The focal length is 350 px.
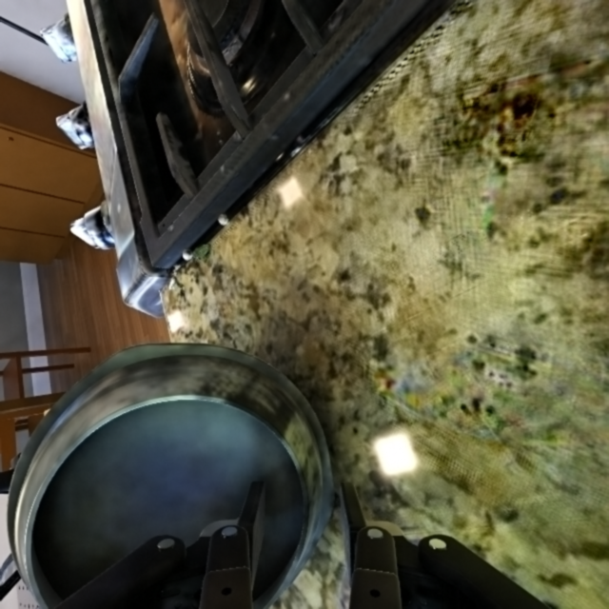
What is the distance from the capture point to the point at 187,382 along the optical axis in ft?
0.464

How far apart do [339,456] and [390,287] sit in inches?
3.52

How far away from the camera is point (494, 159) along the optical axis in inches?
5.33

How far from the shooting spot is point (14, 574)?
458mm

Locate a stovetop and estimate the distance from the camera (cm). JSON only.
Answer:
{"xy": [363, 32], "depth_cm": 15.4}

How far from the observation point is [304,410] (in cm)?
17.0

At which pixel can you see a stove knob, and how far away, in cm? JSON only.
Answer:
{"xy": [75, 117], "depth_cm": 37.3}

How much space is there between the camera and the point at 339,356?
178mm

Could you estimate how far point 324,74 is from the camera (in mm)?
167

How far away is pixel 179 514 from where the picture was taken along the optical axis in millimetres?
150

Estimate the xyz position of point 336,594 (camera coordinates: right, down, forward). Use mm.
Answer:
(16, 147, 176)

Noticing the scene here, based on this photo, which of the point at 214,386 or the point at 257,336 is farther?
the point at 257,336

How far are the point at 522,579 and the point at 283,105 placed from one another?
231 mm

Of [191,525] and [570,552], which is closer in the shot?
[570,552]

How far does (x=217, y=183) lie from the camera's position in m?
0.217

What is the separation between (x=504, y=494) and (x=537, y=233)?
0.321 feet

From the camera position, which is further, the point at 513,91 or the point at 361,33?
the point at 361,33

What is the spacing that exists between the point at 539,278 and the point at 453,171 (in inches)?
2.16

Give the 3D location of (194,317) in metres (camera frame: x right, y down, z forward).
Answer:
(-0.082, 0.010, 0.260)
